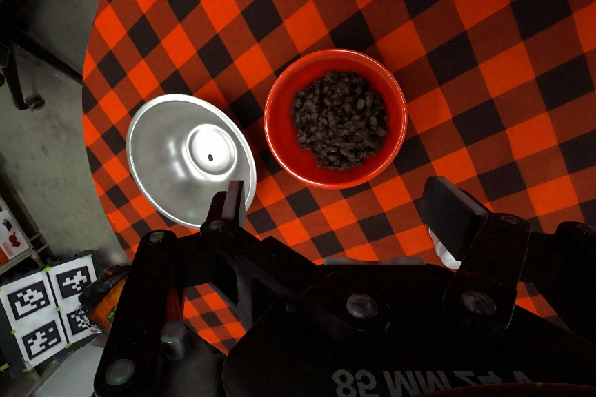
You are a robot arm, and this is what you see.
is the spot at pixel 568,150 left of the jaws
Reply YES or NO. NO
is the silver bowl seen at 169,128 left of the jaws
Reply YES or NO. YES
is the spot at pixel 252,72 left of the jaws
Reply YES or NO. YES
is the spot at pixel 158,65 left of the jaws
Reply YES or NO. YES
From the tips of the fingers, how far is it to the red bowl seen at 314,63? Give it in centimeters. 24.7 cm
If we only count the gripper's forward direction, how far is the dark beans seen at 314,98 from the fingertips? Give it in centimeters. 25.2 cm
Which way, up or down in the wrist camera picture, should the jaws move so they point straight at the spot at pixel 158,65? up
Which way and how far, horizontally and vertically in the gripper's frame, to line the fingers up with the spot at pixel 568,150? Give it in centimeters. right by 30.2 cm; down by 5.0 cm
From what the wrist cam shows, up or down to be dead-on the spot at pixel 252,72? up
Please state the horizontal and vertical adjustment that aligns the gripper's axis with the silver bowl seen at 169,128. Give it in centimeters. left by 17.7 cm; down by 6.5 cm
